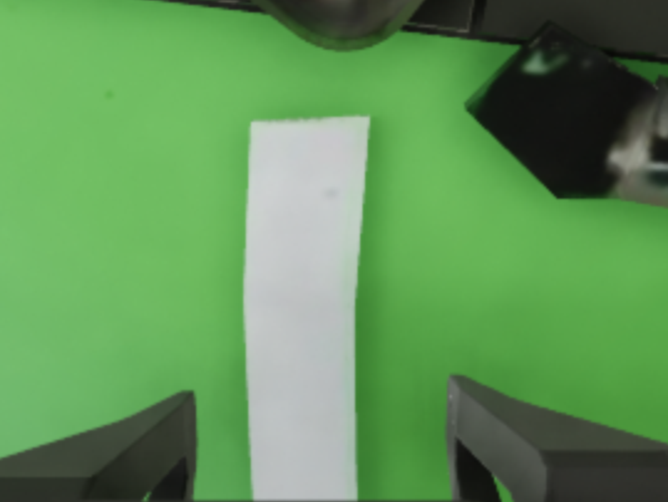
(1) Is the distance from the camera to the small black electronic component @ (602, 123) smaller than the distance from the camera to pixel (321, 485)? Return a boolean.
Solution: true
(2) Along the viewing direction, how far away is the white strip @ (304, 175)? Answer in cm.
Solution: about 20.2 centimeters
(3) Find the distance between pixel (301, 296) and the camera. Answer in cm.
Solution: about 21.1 centimeters
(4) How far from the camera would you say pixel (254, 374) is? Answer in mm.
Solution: about 218 millimeters
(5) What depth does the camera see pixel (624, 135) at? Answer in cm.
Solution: about 19.6 centimeters
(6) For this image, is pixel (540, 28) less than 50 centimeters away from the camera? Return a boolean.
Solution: true
